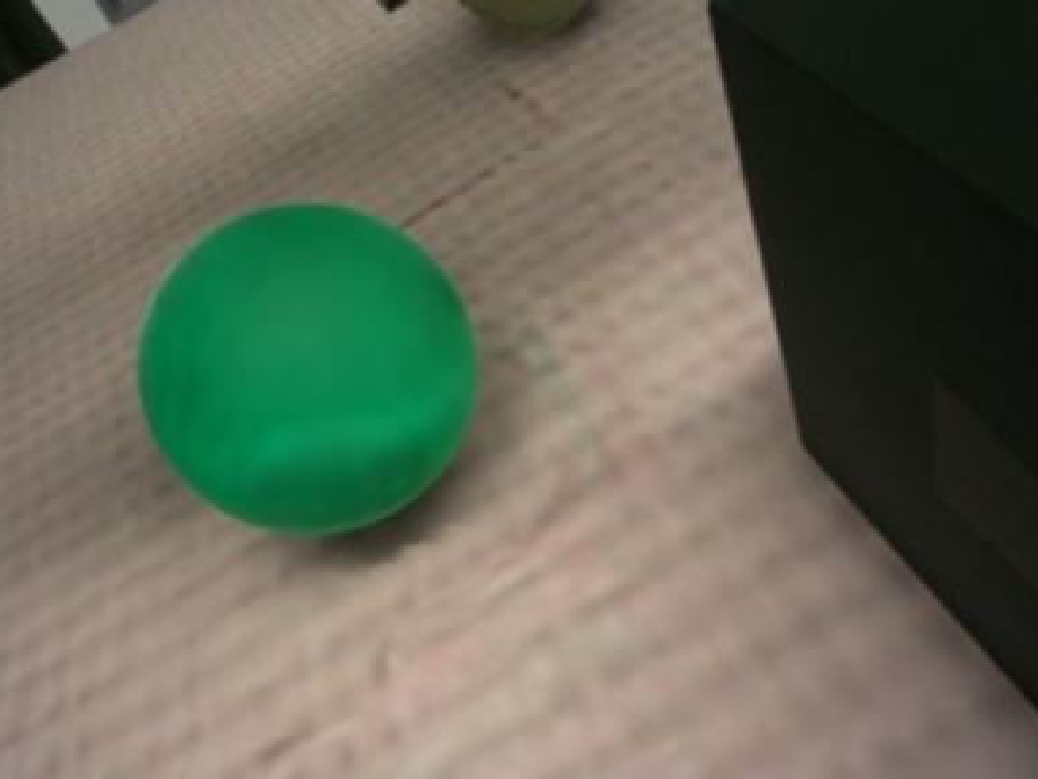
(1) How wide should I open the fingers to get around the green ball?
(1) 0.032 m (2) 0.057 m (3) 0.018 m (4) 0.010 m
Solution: (2)
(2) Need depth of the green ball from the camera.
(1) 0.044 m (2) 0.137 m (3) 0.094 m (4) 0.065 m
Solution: (2)
